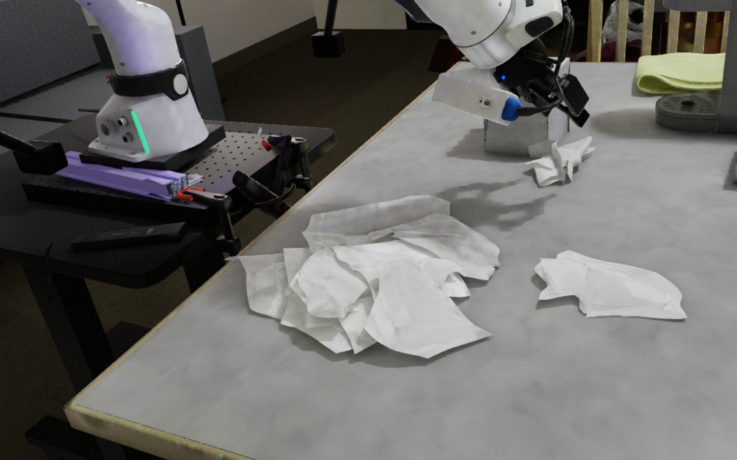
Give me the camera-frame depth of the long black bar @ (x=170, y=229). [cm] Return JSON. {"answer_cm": 112.1}
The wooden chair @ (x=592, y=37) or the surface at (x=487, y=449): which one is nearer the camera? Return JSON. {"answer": "surface at (x=487, y=449)"}
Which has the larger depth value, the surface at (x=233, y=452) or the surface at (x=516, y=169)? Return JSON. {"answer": "surface at (x=516, y=169)"}
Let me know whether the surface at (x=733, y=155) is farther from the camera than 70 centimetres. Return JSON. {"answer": true}
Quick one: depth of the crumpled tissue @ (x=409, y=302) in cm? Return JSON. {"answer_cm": 77.7}
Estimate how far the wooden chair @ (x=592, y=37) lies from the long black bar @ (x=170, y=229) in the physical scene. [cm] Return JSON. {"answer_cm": 126.7}
